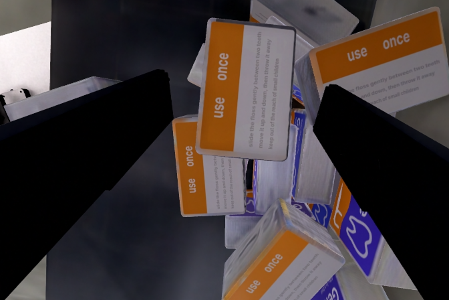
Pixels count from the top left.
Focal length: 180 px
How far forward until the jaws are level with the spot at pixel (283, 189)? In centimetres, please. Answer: 2.9 cm
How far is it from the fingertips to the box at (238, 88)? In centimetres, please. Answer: 2.0 cm
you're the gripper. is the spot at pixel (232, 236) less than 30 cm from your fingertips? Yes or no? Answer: yes
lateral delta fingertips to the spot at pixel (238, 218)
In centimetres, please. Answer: 0.6 cm left
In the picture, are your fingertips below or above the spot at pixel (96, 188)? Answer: above
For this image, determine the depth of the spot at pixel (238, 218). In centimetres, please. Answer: 16.6 cm
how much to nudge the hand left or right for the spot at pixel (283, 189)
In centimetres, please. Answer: 3.4 cm right
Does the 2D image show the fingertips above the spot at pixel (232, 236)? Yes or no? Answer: yes
